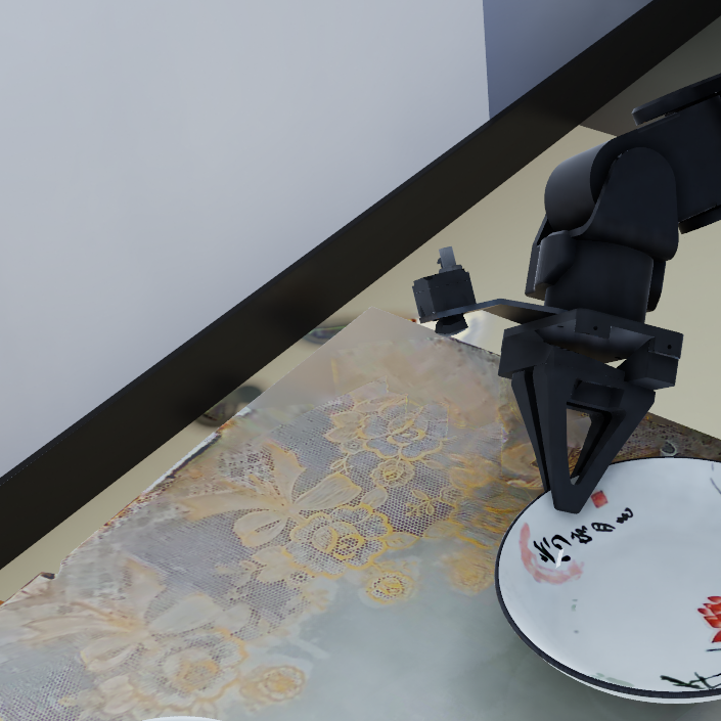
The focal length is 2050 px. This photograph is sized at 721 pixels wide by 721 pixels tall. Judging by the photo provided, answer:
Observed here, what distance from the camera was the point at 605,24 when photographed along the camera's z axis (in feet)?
9.849

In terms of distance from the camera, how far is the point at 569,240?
1.123m

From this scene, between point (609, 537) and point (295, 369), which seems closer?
point (609, 537)

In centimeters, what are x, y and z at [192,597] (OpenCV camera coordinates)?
(-9.4, 13.3, 115.4)

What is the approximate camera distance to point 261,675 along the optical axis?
3.607ft

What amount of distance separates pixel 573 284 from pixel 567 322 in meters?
0.031

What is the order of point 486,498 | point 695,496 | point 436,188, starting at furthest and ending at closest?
point 436,188
point 486,498
point 695,496

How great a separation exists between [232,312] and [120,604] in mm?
1359

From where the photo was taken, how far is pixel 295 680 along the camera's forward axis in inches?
43.08

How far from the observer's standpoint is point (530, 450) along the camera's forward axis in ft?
4.049

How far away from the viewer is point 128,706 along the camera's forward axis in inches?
42.91

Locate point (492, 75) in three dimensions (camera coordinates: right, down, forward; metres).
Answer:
(0.181, -0.391, 2.806)

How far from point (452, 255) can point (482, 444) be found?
17.5 centimetres

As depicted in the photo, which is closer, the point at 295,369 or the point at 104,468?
the point at 295,369

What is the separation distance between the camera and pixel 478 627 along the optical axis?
1.114 meters

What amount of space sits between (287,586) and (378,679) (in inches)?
3.66

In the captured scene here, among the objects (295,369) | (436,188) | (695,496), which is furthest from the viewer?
(436,188)

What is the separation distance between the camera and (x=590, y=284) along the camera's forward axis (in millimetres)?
1115

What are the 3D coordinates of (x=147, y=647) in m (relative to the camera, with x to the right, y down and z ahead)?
(-0.116, 0.157, 1.125)

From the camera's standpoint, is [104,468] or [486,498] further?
[104,468]

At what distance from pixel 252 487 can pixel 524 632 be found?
25.3 cm

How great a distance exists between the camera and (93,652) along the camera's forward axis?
1125mm

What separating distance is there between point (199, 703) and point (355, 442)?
22.8cm
